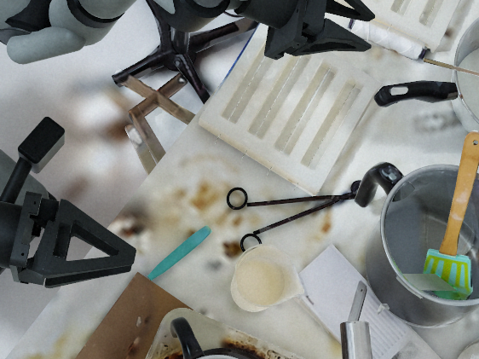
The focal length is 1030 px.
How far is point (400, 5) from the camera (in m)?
1.407
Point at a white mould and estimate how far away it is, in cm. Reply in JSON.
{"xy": [295, 125], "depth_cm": 134.3}
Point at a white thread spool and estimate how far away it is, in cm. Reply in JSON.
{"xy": [407, 42], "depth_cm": 137.4}
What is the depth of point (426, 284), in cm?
121.8
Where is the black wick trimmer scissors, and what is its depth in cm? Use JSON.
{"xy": [350, 195], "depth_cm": 133.0}
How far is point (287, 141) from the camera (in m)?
1.337
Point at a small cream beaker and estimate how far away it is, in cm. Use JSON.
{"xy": [270, 282], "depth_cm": 125.1}
